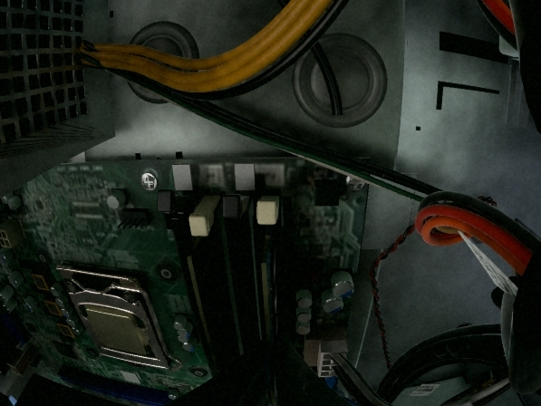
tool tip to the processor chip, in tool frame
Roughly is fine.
8 centimeters left, 1 centimeter down and 1 centimeter forward.

